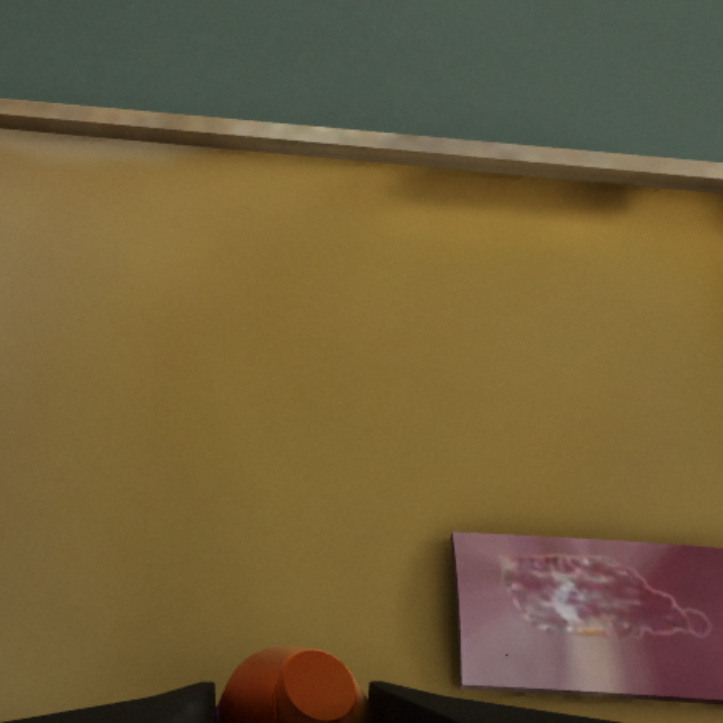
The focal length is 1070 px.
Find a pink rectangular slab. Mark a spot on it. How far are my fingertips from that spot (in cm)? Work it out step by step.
Where the fingertips would meet: pixel (291, 721), depth ≈ 17.8 cm
Pink rectangular slab: pixel (614, 612), depth ≈ 22.0 cm
Forward = object depth - fingertip depth = 22.0 - 17.8 = 4.2 cm
Right of the fingertips ≈ 6.8 cm
Down from the fingertips ≈ -0.3 cm
Distance = √(forward² + right² + down²) = √(4.2² + 6.8² + (-0.3)²) = 8.0 cm
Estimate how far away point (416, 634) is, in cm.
22.3
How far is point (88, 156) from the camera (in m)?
0.303
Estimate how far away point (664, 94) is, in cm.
41.4
